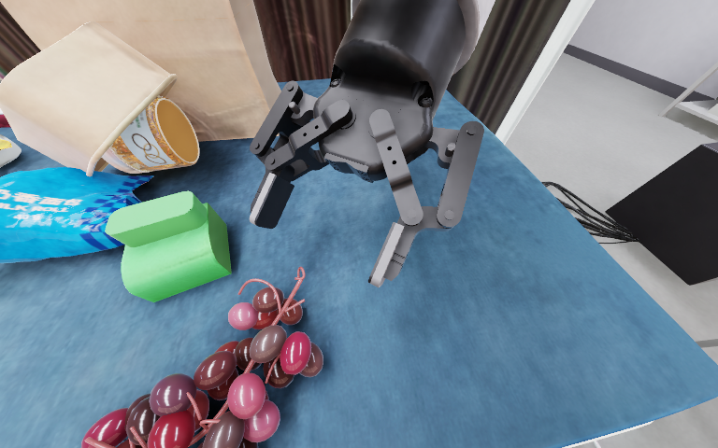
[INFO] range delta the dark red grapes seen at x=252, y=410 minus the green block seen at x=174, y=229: -6.3 centimeters.
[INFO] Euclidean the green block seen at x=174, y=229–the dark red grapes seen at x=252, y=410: 14.7 centimeters.
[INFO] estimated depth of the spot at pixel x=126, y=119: 17.5 centimeters.
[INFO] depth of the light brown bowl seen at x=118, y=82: 17.5 centimeters.
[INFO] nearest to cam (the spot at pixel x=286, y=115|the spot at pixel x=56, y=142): The spot at pixel x=286, y=115.
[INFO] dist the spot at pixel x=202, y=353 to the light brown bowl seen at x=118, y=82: 23.0 centimeters.
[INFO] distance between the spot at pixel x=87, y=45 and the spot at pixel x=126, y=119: 5.8 centimeters.
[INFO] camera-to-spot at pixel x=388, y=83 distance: 12.6 centimeters.
